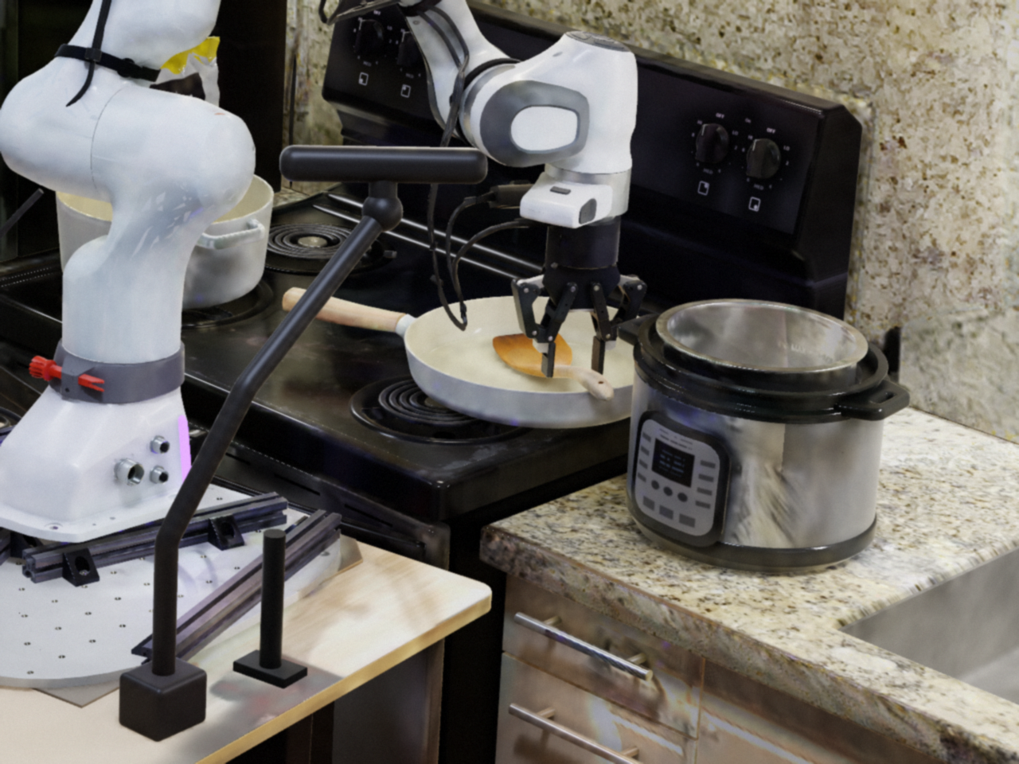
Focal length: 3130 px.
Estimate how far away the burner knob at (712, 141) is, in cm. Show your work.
True size ~ 4.5 cm
Opposite edges: (712, 123), (712, 163)
Size in the image = 163 - 123 = 40 px
Depth = focal length * true size / size in the image = 3130 * 4.5 / 40 = 352.1 cm
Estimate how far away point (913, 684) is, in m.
2.859
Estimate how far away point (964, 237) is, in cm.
342.6
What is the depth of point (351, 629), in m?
2.825
